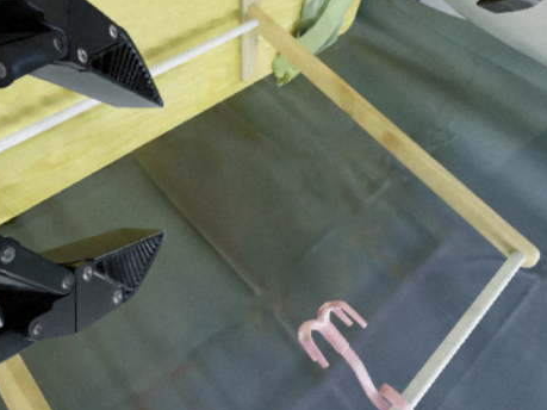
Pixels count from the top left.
- How far is the pink hook at (354,362) from me, looking through this camera? I need it in cm. A rough figure will do. Format: JSON
- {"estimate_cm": 30}
- Which is closest to the camera between the point at (144,38) and the point at (166,104)? Format: JSON
- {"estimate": "point at (144,38)"}
- Estimate how far the point at (144,38) lies from the pink hook at (354,362) in the physical scene. I need it in cm. A rough figure will do. Format: JSON
- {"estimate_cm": 42}
- distance camera the point at (132,10)
I need it in cm. A rough figure will do. Format: JSON
- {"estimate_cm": 37}
- Compare the depth of the wooden clothes rack at (255,25) and the point at (45,125); which is closer to the camera? Format: JSON
- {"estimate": "point at (45,125)"}
